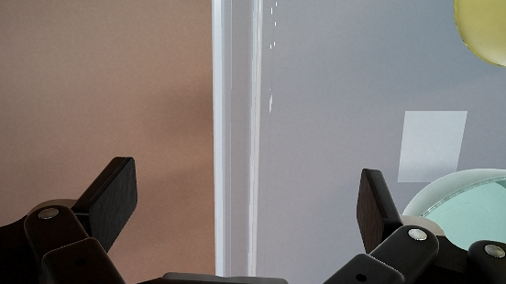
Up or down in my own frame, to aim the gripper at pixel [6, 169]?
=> down
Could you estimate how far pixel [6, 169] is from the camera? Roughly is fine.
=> around 25 centimetres
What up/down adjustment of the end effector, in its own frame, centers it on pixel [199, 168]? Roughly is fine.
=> down 4 centimetres
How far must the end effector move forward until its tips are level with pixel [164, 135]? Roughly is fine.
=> around 7 centimetres
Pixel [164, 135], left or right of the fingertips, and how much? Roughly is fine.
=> left 6 centimetres
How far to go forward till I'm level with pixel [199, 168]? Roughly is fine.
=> around 7 centimetres
